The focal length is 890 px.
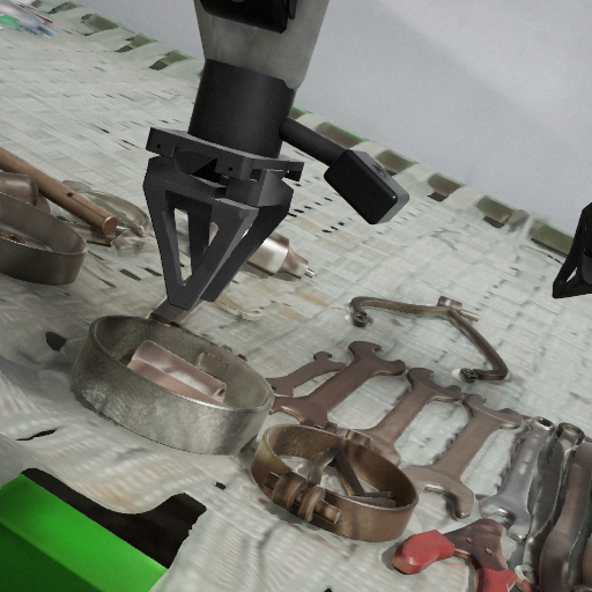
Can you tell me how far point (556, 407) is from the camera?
0.86m

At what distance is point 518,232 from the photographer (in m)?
1.45

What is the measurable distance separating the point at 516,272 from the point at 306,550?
852 millimetres

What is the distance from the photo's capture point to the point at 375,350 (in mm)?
844

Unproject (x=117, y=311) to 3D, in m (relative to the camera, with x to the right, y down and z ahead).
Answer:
(-0.146, 0.013, 0.725)

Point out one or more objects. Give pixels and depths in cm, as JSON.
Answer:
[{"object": "ring spanner", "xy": [550, 565], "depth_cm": 53.8}, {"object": "large metal ring", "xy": [253, 397], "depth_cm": 61.9}, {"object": "brown metal clamp ring", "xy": [372, 512], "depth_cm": 50.8}, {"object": "red handled pliers", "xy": [407, 561], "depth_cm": 49.1}, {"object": "open end wrench", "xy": [423, 386], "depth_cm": 79.6}]

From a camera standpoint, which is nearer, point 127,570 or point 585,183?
point 127,570

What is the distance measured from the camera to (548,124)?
5.037 ft

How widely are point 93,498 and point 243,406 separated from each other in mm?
208

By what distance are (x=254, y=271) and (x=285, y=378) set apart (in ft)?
0.79

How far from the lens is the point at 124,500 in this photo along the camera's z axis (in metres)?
0.45

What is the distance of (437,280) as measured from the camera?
109.1cm

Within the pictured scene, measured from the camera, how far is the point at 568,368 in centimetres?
96.5

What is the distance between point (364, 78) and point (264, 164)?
47.04 inches

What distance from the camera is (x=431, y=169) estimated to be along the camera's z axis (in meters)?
1.58

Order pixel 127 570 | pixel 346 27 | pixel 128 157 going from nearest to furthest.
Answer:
pixel 127 570, pixel 128 157, pixel 346 27

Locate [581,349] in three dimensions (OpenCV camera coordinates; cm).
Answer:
(33.3, 6.3, 103.4)
